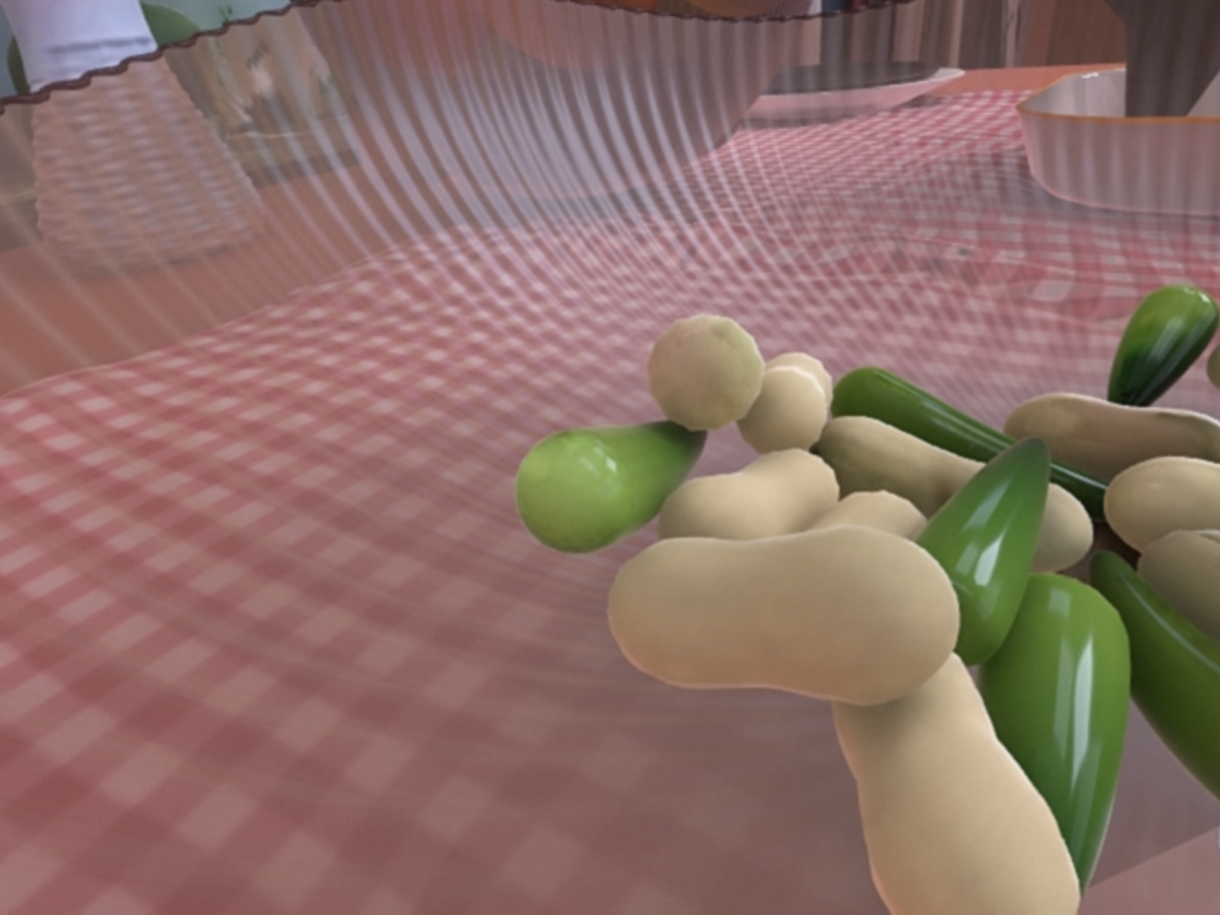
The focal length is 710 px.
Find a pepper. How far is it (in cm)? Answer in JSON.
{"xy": [614, 496], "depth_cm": 8.2}
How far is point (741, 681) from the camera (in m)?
0.070
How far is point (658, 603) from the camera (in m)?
0.072
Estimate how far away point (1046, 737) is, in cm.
6.8
